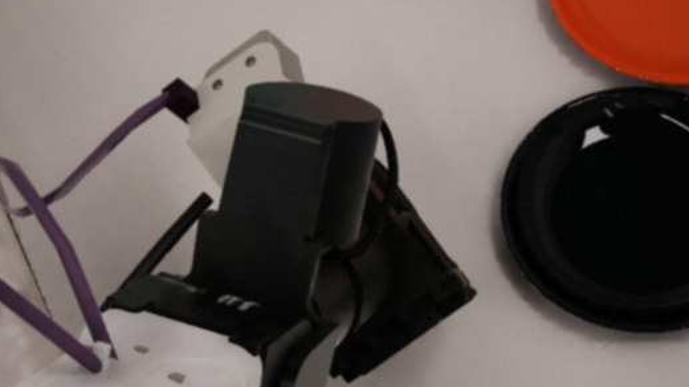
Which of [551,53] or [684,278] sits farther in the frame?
[551,53]

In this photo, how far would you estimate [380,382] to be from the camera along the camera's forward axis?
3.033 feet

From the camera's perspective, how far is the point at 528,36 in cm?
102.6

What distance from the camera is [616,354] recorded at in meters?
0.921

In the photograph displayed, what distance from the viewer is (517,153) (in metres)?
0.966

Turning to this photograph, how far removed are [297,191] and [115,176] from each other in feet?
1.094

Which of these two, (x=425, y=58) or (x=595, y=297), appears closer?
(x=595, y=297)

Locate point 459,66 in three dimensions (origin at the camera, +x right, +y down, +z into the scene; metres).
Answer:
(0.066, -0.073, 1.019)

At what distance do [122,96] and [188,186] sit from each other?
0.075 m

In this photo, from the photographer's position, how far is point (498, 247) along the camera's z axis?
958mm

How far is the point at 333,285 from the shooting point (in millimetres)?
740

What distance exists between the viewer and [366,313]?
0.778 m

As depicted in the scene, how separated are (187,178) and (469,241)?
6.45 inches

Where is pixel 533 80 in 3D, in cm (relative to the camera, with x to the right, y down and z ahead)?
(10.8, -6.5, 101.0)

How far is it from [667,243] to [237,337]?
0.377 meters

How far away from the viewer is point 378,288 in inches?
31.06

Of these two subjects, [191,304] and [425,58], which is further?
[425,58]
